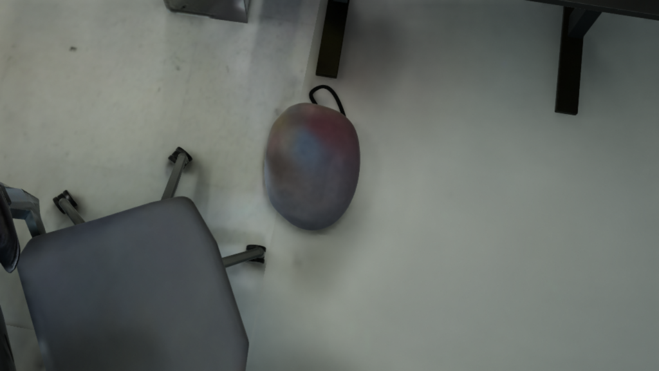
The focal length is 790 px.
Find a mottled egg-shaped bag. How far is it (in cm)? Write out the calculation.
Location: (316, 161)
Edge pixels: (265, 157), (360, 157)
Apparent size = 360 - 265 = 95 px
Real size ≈ 29.6 cm
Depth = focal length × real size / apparent size = 790 × 29.6 / 95 = 246.1 cm
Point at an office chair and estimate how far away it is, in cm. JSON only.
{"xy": [153, 292], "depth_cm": 203.0}
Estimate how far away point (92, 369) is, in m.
1.98
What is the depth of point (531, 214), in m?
2.52
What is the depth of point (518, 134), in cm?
258.7
